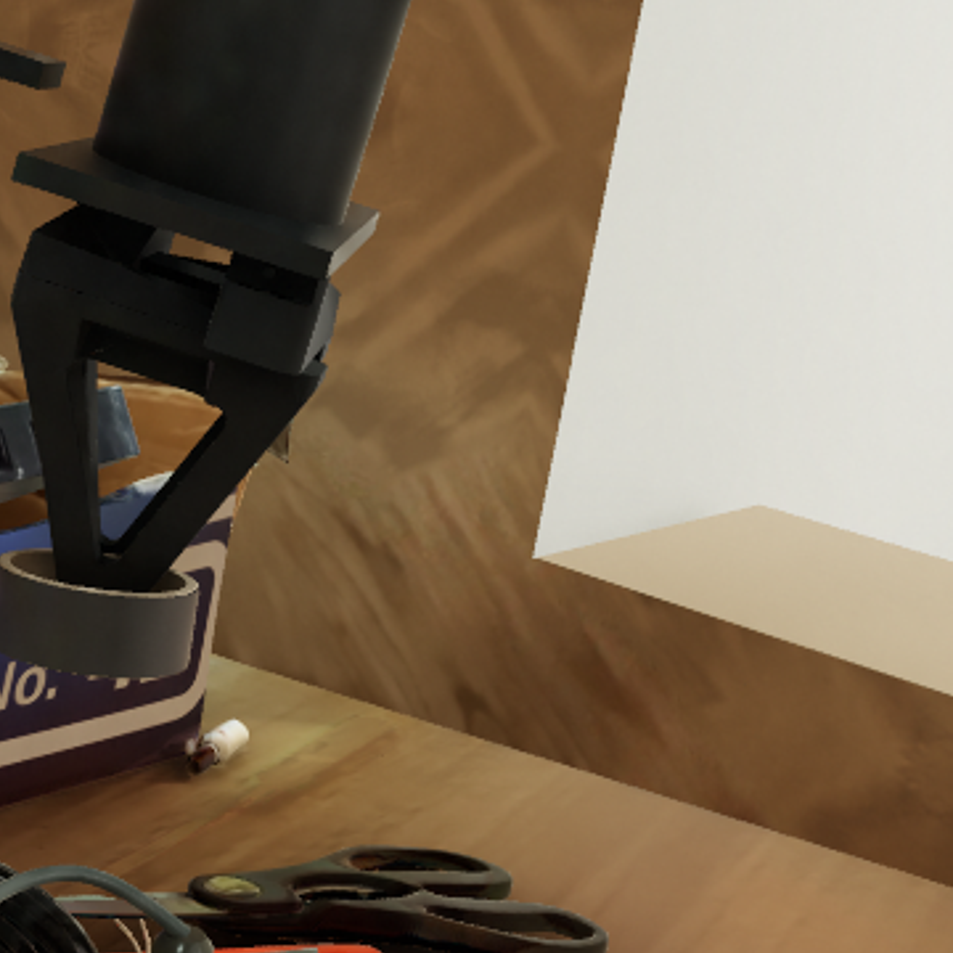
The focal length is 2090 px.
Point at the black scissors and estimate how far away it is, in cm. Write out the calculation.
Pixel: (334, 906)
Edges: (193, 878), (584, 917)
Size in the image = sqrt((584 - 193)^2 + (917 - 878)^2) = 393 px
Physical size: about 12.1 cm
Distance from the camera = focal length * physical size / size in the image = 2090 * 12.1 / 393 = 64.3 cm
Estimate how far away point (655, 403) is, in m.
1.208
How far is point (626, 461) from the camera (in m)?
1.189
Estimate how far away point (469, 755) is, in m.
0.784
